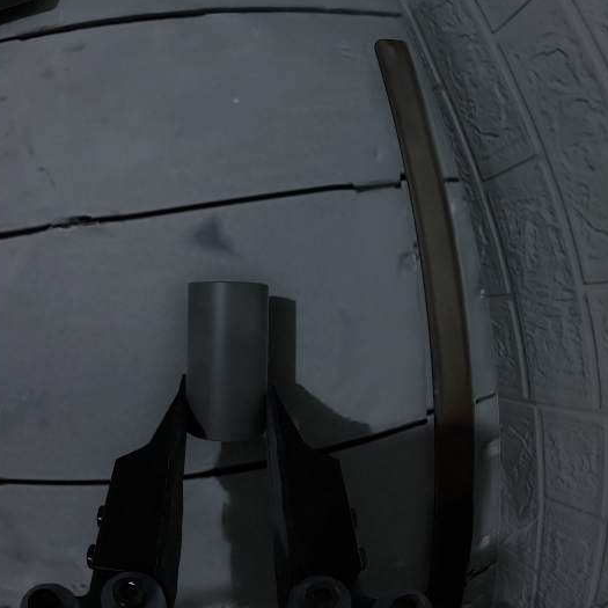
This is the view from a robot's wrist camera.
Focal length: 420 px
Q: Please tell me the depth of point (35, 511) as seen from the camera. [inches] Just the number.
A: 4.5
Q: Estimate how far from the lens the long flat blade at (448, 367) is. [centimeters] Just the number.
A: 15.2
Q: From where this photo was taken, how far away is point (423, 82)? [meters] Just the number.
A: 0.152
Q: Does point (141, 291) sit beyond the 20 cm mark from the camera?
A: Nope.
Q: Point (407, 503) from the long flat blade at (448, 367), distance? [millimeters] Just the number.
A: 54
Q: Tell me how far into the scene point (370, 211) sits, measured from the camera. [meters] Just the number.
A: 0.146
